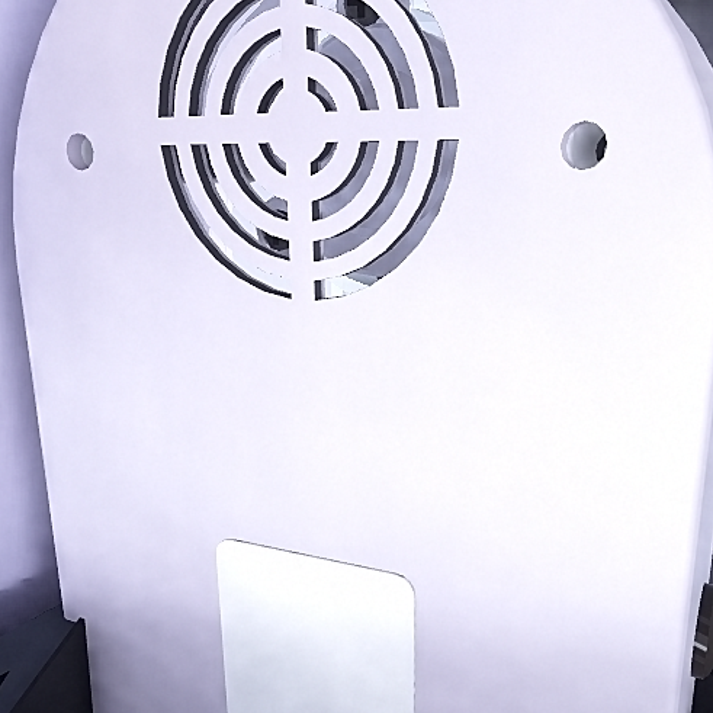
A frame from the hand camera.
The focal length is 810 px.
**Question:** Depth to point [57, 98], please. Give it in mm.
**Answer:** About 80 mm.

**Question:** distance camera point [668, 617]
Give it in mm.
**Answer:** About 62 mm.

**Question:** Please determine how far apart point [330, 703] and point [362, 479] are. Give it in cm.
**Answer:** About 2.5 cm.

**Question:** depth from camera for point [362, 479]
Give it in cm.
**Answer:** About 7.3 cm.

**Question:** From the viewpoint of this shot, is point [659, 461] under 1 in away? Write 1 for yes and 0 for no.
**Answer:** 0

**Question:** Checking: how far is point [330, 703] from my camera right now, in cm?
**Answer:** About 7.9 cm.

